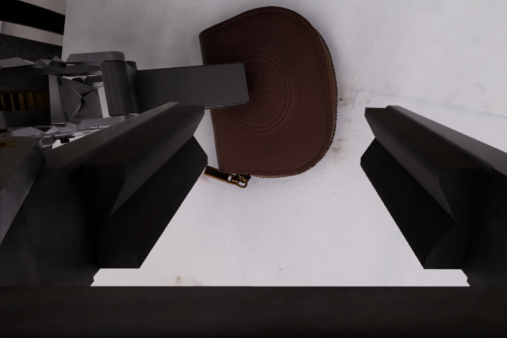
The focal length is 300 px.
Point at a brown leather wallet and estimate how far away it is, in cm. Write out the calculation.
Pixel: (282, 124)
Endpoints: (265, 6), (272, 178)
Size in pixels = sqrt((272 - 265)^2 + (178 - 6)^2) = 172 px
Real size ≈ 11.0 cm
Distance = focal length * real size / size in pixels = 300 * 11.0 / 172 = 19.2 cm
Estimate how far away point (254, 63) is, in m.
0.192
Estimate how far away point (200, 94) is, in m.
0.166
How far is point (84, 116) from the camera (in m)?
0.169
